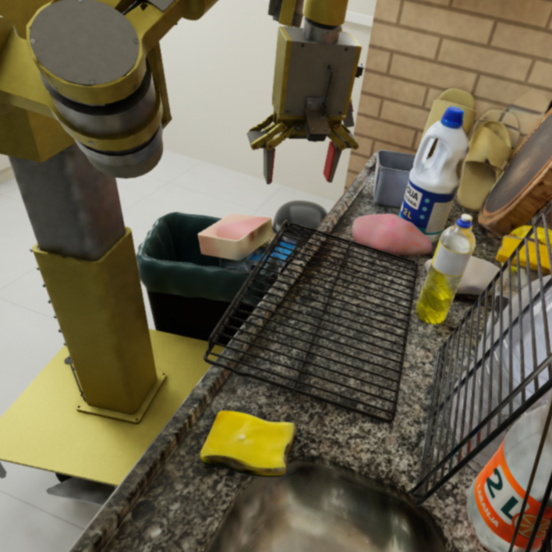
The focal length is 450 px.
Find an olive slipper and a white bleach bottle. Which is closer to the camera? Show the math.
Olive slipper: pixel (480, 179), depth ≈ 119.7 cm
White bleach bottle: pixel (420, 199), depth ≈ 97.9 cm
Compare the depths: 97.9 < 119.7
Closer to the camera: white bleach bottle
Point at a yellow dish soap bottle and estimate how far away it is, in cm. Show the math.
Location: (450, 269)
Endpoints: (428, 270), (460, 281)
Size in pixels = √((460 - 428)² + (281 - 270)²) = 34 px
Actual size ≈ 5.8 cm
Distance from the camera = focal length · actual size / size in pixels = 450 · 5.8 / 34 = 76.8 cm
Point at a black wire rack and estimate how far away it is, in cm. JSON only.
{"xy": [488, 440], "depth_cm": 45.0}
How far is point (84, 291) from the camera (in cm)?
93.3
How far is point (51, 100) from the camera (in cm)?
35.9
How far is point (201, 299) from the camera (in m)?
1.43
